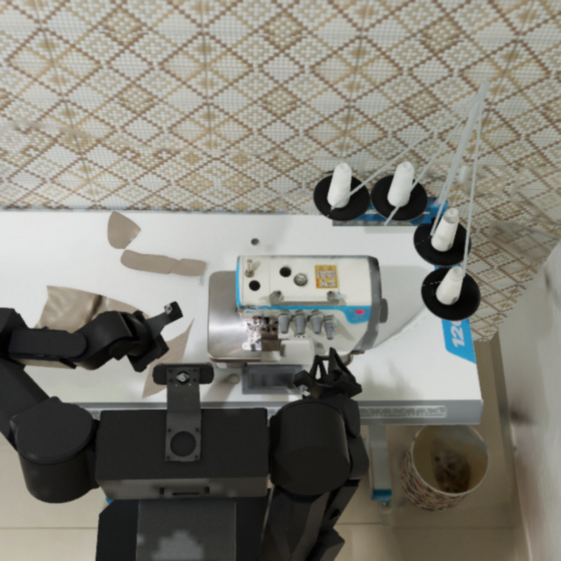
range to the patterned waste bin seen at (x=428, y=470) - 8.1 ft
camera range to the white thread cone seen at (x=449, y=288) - 5.5 ft
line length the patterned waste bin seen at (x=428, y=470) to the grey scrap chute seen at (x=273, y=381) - 2.7 ft
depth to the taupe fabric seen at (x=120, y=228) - 6.4 ft
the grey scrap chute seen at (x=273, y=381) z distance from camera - 6.2 ft
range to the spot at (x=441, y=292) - 5.6 ft
